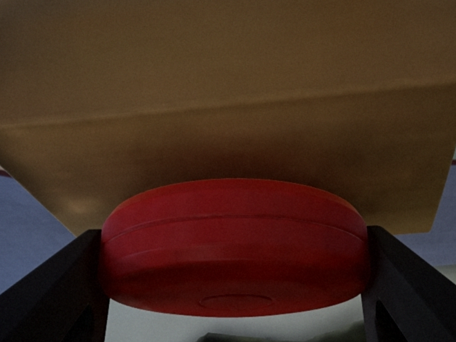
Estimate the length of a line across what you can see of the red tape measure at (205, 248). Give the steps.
Physical span ≈ 4.7 cm
Edges: (100, 248), (368, 248)
Span in pixels = 368 − 100 = 268 px
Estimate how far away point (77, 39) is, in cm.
10.2
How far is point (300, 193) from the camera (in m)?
0.094
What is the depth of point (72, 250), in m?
0.097
